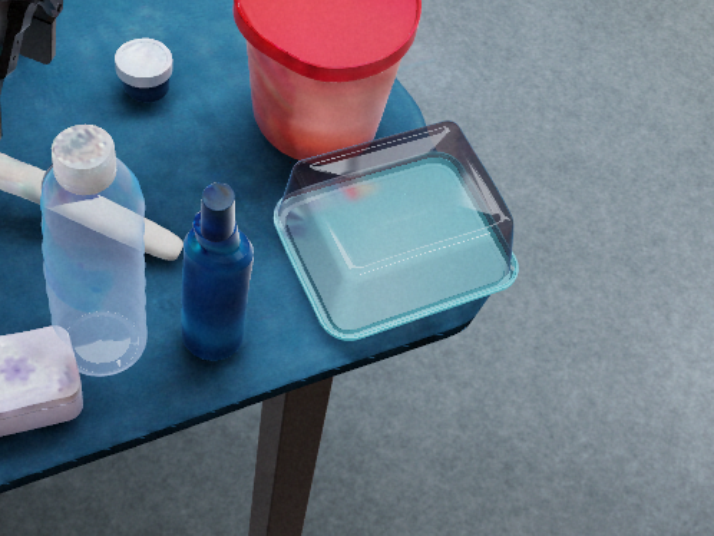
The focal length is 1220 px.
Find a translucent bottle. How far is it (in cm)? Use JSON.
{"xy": [88, 227], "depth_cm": 62.2}
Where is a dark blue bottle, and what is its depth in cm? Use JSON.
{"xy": [204, 326], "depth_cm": 71.7}
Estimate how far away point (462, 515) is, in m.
1.526
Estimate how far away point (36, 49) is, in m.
0.725
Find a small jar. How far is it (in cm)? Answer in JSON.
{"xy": [145, 69], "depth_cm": 83.5}
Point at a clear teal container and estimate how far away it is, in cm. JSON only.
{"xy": [362, 222], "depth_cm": 75.7}
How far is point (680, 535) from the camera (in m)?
1.558
